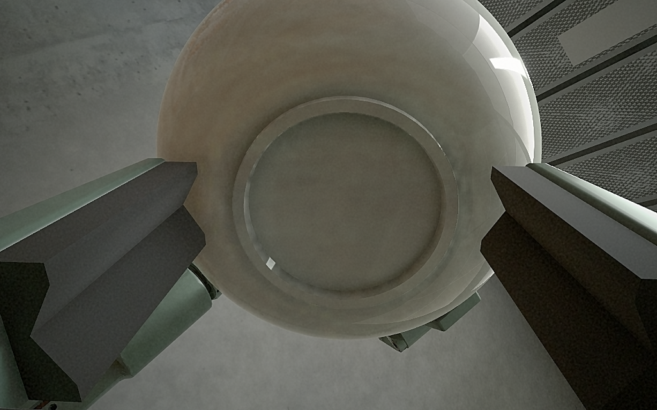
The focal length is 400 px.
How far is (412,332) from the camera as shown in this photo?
8.41 inches

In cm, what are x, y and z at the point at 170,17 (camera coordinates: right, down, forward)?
(-41.6, -49.6, 105.9)

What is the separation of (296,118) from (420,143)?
31 millimetres

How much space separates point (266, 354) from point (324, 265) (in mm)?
904

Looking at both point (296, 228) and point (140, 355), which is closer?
point (296, 228)

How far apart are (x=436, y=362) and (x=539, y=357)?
1.763 feet

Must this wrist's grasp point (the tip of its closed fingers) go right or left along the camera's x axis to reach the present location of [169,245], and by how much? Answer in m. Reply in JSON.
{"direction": "left", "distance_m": 0.037}

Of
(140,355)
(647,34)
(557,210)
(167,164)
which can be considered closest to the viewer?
(557,210)

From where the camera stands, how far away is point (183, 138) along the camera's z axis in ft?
0.360

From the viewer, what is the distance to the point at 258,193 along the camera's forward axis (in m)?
0.108

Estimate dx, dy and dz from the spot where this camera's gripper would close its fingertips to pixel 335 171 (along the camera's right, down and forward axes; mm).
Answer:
(-2, -6, 1)

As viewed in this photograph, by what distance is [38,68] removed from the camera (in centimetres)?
85.1

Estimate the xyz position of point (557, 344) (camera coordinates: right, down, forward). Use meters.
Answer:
(0.035, 0.021, 0.061)

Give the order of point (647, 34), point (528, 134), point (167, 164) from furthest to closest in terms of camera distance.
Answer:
point (647, 34), point (528, 134), point (167, 164)

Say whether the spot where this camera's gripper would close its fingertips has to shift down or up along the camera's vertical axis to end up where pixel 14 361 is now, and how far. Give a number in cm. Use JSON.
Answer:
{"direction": "down", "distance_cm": 2.3}

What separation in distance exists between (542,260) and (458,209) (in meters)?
0.036

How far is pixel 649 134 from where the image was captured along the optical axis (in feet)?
3.366

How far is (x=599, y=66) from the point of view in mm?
1030

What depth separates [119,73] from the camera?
0.943 metres

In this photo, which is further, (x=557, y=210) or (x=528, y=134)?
(x=528, y=134)

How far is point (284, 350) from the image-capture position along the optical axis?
970mm

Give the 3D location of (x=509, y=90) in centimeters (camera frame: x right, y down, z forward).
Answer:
(4.8, -3.0, 10.6)

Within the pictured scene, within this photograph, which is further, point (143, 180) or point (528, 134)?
point (528, 134)

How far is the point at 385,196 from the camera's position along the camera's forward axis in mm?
107

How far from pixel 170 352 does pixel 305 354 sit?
0.322 meters

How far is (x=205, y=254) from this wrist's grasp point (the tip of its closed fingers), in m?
0.047

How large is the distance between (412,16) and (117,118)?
96.6 cm
